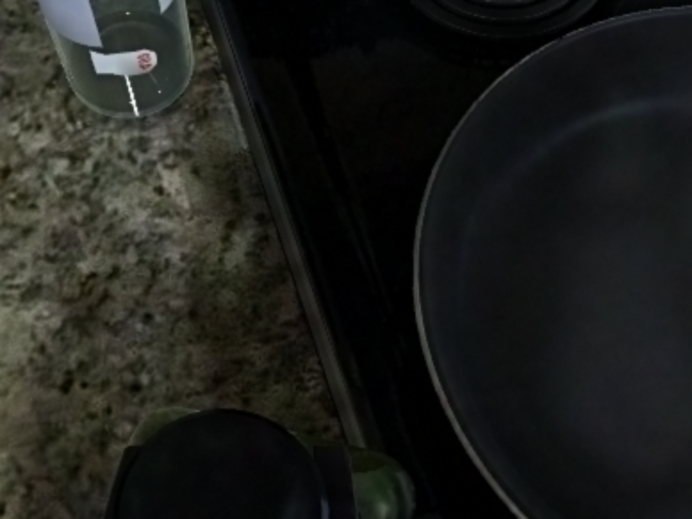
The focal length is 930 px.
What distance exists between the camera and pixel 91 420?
450 millimetres

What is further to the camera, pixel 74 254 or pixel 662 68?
pixel 74 254

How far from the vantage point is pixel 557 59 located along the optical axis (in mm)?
426

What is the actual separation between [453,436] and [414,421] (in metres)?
0.020

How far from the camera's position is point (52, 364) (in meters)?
0.460

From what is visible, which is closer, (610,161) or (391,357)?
(391,357)

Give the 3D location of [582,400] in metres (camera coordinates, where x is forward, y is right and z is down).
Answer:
(0.399, 0.100, 0.060)

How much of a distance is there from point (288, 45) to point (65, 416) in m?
0.220

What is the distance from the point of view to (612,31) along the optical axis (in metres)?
0.430

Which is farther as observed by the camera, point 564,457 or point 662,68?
point 662,68

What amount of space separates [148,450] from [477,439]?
0.779 ft

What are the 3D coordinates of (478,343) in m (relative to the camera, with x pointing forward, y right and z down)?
(0.404, 0.057, 0.036)

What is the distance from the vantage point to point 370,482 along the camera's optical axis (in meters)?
0.207

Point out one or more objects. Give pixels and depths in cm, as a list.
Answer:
- clear bottle (120, 34): 44.8 cm

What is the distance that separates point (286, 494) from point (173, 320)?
0.352 m

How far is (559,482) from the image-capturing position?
38.3 centimetres

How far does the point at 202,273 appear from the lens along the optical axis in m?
0.485

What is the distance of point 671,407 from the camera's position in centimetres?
40.0
